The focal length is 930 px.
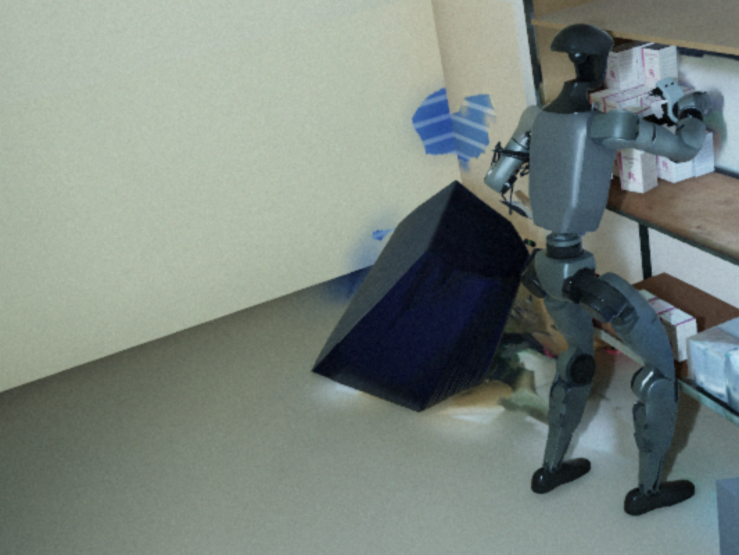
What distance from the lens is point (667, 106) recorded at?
2360 mm

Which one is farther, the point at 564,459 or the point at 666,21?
the point at 564,459

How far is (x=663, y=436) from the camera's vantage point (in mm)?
2402

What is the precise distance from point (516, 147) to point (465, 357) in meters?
0.884

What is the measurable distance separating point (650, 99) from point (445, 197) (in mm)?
888

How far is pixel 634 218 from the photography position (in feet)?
7.889

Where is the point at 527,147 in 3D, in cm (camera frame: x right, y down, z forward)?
(40.1, -32.8, 235.0)

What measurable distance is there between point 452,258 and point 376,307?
399mm

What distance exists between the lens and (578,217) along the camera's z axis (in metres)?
2.192

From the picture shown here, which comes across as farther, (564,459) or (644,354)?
(564,459)

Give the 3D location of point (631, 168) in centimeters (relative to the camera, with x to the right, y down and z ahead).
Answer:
(71.7, -29.8, 254.3)

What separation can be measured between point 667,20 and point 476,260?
3.079 feet

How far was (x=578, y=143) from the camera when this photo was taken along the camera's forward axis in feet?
6.968

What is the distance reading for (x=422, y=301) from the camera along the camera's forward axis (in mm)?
2968

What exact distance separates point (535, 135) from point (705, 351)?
700mm

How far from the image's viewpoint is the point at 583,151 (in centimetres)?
212.6

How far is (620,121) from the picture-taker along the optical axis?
6.784ft

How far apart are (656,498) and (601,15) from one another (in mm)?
1278

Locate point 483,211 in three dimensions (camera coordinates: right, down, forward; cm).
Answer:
(38.2, -22.1, 311.6)

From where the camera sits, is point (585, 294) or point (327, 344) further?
point (327, 344)

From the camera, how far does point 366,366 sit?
3.271 meters

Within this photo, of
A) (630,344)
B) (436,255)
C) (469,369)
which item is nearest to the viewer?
(630,344)

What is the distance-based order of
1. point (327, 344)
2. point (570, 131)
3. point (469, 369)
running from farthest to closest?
point (327, 344)
point (469, 369)
point (570, 131)
